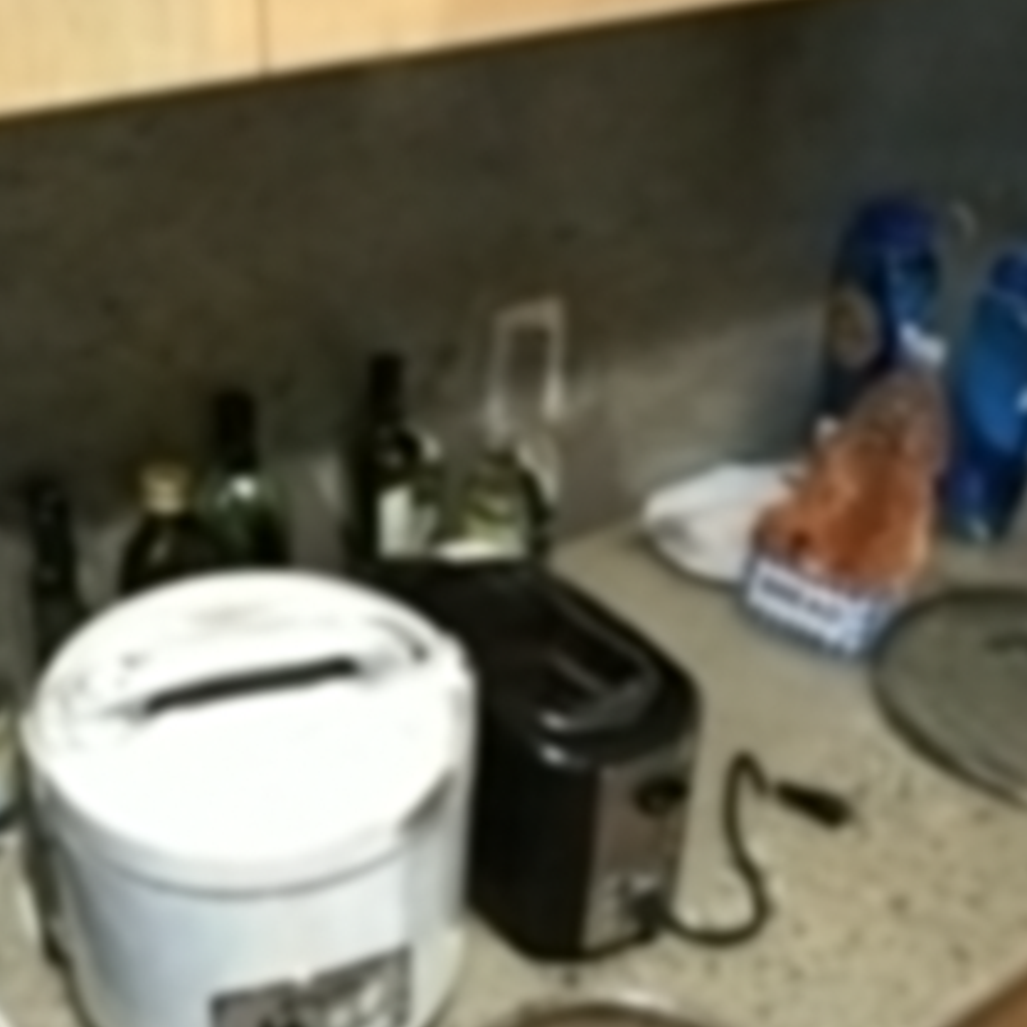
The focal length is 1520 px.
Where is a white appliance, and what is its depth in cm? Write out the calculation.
Position in the image: (190, 858)
Edges: (22, 827), (467, 841)
Apparent size = √((467 − 22)² + (841 − 827)²) = 445 px
Actual size ≈ 25.7 cm
Distance = focal length × actual size / apparent size = 1520 × 25.7 / 445 = 87.8 cm
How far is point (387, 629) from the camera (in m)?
0.909
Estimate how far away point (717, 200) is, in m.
1.382
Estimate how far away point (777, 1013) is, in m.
1.028
